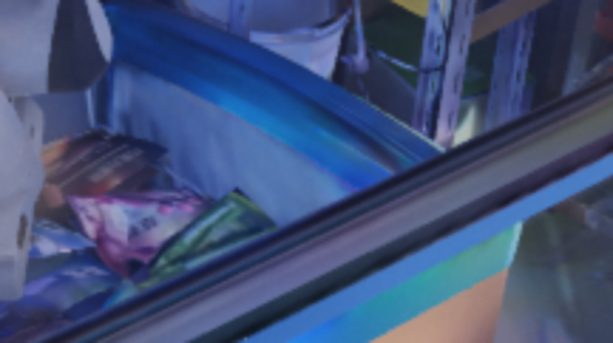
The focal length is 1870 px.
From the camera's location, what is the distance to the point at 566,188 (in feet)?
5.244

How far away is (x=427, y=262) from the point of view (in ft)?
4.926

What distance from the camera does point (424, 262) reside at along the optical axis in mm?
1499

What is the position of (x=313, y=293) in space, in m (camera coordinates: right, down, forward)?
(0.005, 0.093, 1.431)

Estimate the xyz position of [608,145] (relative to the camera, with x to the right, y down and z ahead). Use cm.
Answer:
(26.5, -2.3, 163.6)

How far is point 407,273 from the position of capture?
1.489 m

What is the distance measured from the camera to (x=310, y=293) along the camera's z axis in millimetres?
1431

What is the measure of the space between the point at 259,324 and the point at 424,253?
16.8cm

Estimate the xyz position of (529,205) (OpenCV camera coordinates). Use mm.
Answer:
(187, 28, 1569)

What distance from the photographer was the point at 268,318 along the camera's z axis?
1.402 m

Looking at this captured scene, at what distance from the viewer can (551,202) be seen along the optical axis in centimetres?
159.3

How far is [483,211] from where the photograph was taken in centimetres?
153.9

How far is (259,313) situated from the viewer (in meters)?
1.406

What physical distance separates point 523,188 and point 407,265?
14.8cm

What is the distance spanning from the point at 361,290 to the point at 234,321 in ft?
0.379
